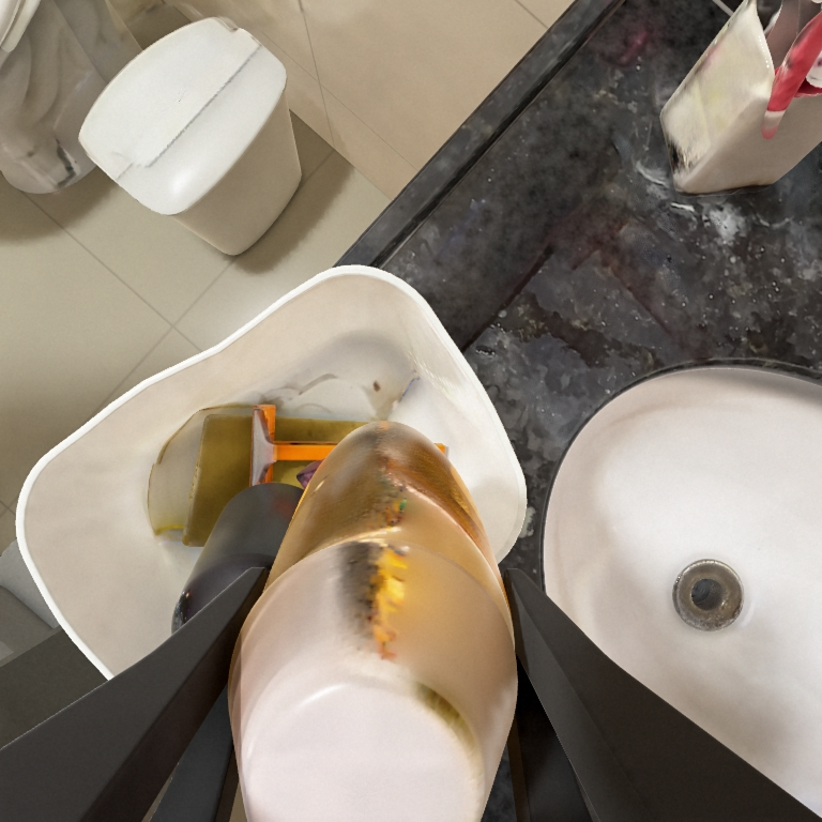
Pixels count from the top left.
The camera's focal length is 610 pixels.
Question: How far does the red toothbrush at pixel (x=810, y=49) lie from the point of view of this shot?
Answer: About 22.5 centimetres.

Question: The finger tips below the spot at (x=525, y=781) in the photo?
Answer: No.

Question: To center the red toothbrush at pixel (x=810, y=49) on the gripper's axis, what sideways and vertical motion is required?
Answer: Right: 15.4 centimetres, up: 10.0 centimetres.

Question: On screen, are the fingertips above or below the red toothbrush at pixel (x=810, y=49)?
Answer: Below.

